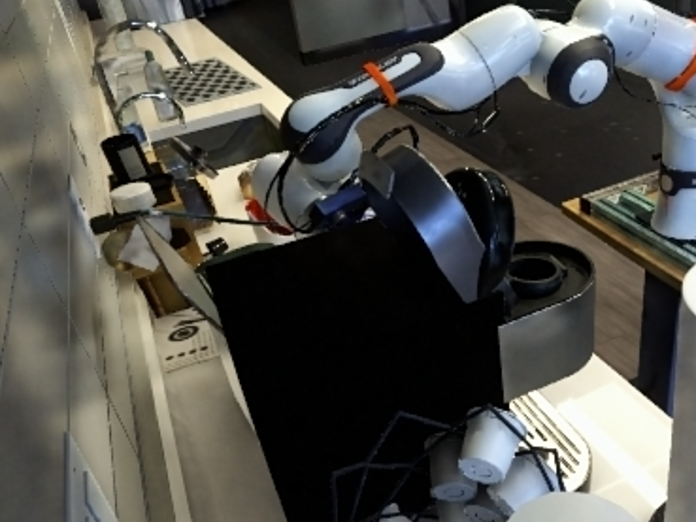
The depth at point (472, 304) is 54 cm.
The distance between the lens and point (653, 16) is 105 cm.
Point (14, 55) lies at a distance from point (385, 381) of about 71 cm.
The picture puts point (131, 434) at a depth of 79 cm.
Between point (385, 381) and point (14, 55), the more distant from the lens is point (14, 55).
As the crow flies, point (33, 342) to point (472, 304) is 34 cm.
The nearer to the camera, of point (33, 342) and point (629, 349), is point (33, 342).
